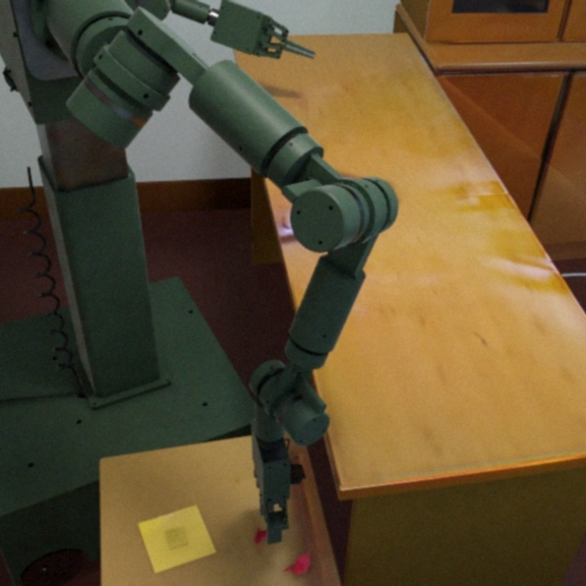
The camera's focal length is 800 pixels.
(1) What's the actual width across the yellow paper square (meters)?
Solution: 0.10 metres
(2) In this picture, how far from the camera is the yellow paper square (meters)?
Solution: 1.32 metres
